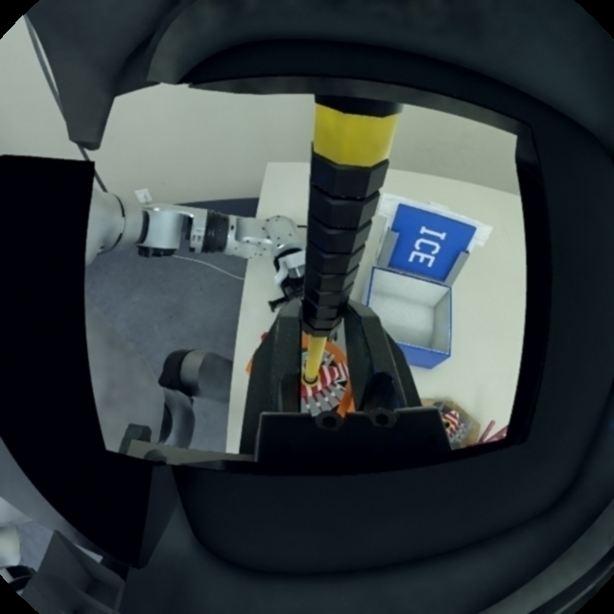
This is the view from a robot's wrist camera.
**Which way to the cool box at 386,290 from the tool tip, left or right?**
right

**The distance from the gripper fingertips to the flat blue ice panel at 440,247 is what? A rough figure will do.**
roughly 30 centimeters

